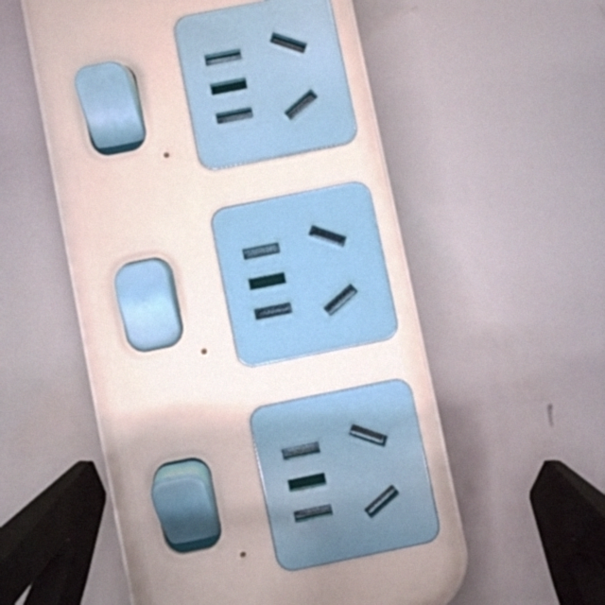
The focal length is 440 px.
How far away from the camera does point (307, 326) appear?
91mm

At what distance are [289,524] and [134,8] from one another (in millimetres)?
112

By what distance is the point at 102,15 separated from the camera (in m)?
0.094

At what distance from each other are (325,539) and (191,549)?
28 millimetres

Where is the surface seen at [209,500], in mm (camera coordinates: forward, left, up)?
(87, 18, -39)

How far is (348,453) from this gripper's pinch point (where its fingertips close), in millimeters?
16

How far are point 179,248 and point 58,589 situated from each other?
0.232ft

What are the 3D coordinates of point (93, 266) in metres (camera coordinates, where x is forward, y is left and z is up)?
(0.092, 0.043, 0.008)

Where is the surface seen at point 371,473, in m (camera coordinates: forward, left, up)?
(0.090, -0.014, -0.035)

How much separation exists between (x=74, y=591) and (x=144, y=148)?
9.2 centimetres

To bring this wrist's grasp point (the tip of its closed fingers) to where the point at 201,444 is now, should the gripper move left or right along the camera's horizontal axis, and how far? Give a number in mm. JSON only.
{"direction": "left", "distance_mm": 24}

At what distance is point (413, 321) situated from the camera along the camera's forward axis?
93mm

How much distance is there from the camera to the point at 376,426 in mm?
90

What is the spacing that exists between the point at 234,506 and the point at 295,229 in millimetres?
58

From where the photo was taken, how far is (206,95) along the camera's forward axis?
9.3 cm

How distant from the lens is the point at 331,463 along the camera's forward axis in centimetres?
9.0

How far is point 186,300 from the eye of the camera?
9.1 centimetres

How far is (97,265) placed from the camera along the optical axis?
0.092 meters

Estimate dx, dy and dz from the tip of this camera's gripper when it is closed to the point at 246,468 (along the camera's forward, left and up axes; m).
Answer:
(-0.011, 0.015, 0.006)

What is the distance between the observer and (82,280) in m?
0.092

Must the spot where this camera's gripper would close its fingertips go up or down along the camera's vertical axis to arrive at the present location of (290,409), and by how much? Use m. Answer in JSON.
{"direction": "up", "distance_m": 0.018}

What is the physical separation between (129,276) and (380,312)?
2.02 inches
